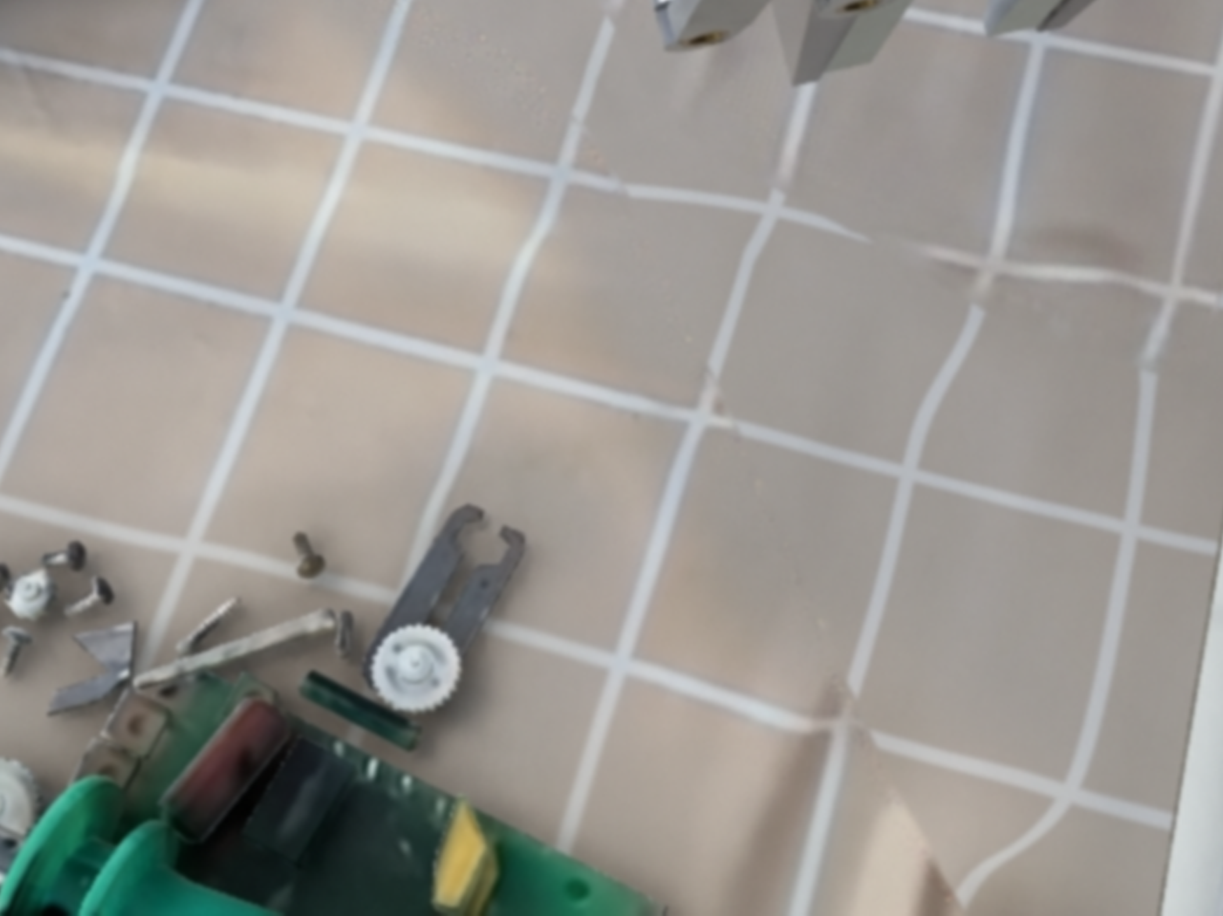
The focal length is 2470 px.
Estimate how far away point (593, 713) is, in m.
0.444
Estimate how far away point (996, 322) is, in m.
0.478
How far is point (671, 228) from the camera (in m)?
0.492
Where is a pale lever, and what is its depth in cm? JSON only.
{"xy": [287, 633], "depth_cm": 44.9}
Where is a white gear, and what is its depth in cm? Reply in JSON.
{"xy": [415, 685], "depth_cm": 43.9}
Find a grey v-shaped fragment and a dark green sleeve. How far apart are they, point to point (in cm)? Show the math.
Grey v-shaped fragment: pixel (115, 657), depth: about 45.0 cm
Dark green sleeve: pixel (378, 720), depth: about 43.9 cm
Offset across the image: about 5.0 cm
Depth offset = 45.0 - 43.9 = 1.1 cm
Straight-line distance = sqrt(offset across the image^2 + depth offset^2) = sqrt(5.0^2 + 1.1^2) = 5.1 cm
